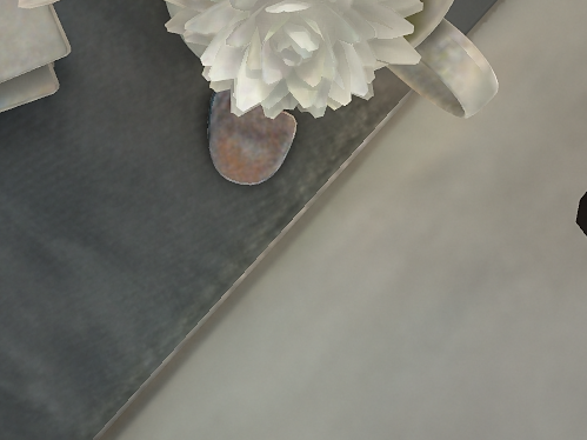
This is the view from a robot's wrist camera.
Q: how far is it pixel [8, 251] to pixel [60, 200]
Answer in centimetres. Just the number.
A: 4
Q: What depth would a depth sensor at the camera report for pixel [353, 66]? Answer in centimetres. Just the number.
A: 22
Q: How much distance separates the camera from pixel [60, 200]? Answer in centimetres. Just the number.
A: 50
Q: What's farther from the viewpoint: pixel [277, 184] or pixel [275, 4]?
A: pixel [277, 184]
